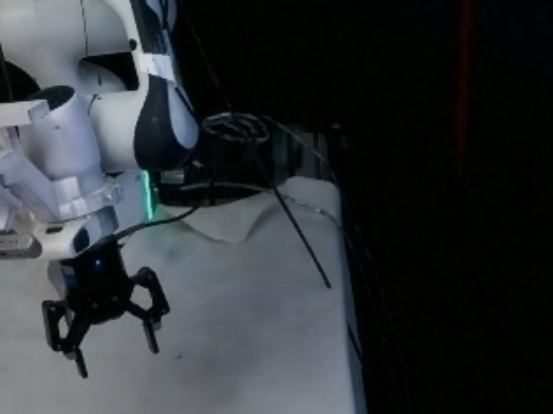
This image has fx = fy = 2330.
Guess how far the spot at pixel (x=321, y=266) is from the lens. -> The spot at pixel (x=321, y=266) sits about 3.3 m away.
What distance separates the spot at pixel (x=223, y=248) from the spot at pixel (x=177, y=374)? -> Best guess: 0.3 m.
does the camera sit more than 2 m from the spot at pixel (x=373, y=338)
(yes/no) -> yes
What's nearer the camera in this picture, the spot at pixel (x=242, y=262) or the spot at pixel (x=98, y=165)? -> The spot at pixel (x=98, y=165) sits closer.
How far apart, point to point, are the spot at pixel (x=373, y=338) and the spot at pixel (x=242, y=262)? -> About 0.6 m, straight-line.
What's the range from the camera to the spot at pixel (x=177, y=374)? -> 3.1 m, roughly.
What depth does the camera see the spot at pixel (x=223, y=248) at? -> The camera is 3.3 m from the spot at pixel (x=223, y=248).
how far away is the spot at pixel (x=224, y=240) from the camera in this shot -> It's 3.3 m away.
